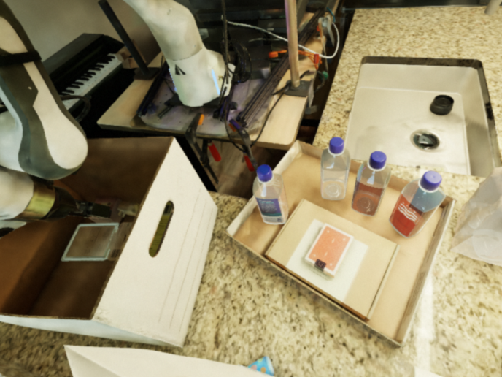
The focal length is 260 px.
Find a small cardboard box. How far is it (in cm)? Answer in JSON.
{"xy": [358, 279], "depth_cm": 51.2}
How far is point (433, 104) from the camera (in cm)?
95.3
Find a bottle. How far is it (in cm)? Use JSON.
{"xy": [419, 196], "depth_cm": 47.0}
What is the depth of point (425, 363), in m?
0.45
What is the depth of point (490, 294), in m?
0.49
